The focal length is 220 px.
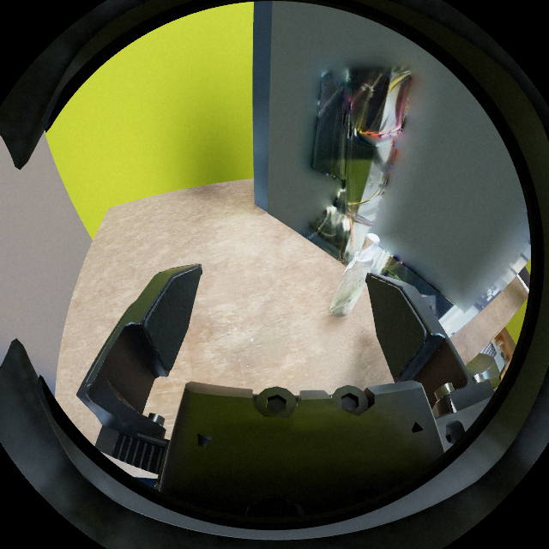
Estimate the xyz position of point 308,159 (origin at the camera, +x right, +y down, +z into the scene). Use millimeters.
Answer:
(48, -163, 284)

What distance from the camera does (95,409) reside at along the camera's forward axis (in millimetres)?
38

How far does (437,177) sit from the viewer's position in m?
0.167

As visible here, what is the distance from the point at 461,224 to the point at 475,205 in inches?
1.07

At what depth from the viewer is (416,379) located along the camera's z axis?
6.3cm

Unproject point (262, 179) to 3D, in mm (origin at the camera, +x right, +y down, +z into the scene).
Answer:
(-23, -176, 385)

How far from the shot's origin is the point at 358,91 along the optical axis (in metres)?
0.171

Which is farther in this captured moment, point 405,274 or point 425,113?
point 405,274

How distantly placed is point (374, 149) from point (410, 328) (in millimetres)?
221

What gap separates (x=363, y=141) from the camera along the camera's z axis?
20.9cm

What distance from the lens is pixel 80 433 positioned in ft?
0.025

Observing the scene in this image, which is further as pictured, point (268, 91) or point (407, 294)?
point (268, 91)

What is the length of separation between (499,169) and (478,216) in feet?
0.181

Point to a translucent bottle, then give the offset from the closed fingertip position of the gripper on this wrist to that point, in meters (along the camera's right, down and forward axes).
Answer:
(354, 274), offset (0.078, 0.001, 0.114)

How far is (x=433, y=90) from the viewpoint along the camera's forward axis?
115 mm

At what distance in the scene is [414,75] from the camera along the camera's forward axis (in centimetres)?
11.7

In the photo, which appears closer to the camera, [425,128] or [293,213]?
[425,128]
